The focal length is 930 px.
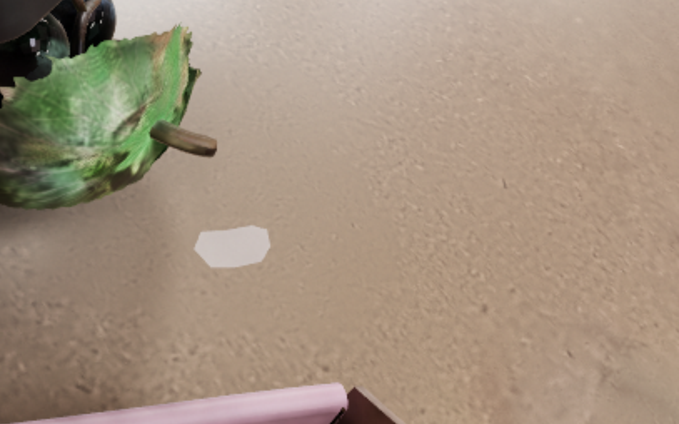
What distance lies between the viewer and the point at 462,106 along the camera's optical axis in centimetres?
29.2

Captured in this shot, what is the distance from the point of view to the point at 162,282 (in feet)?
0.70

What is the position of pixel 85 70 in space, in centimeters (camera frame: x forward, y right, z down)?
(16.9, -4.7, -2.6)

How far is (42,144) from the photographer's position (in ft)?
0.56

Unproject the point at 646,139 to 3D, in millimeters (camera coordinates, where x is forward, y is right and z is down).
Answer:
(319, 103, -25)

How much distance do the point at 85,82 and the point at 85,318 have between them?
0.186ft

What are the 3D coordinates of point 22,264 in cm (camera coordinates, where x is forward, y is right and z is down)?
(20.2, -7.0, 1.2)

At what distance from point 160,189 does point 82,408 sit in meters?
0.06

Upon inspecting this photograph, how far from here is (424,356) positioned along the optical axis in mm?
231

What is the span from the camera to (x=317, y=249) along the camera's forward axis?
23.7 cm

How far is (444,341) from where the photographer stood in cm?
23.6

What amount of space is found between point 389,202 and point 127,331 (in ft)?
0.28

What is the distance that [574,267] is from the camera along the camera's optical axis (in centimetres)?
26.9

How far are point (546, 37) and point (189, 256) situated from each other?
0.17 metres

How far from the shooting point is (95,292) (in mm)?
205

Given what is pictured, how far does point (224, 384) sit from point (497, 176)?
11.5 cm

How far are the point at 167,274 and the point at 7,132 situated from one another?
59 mm

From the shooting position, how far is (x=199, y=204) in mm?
230
